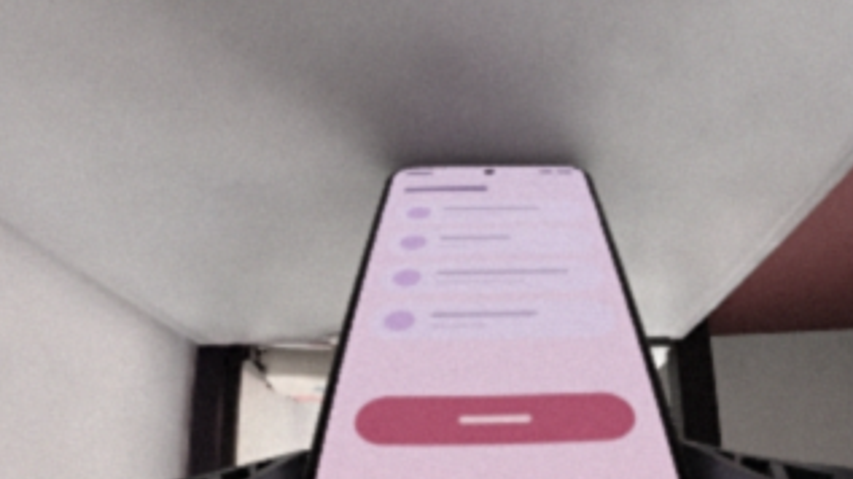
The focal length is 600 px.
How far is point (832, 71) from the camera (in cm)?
16.0
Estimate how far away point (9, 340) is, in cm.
22.2
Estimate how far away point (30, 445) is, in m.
0.231
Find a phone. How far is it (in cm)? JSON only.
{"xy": [485, 410], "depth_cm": 11.8}
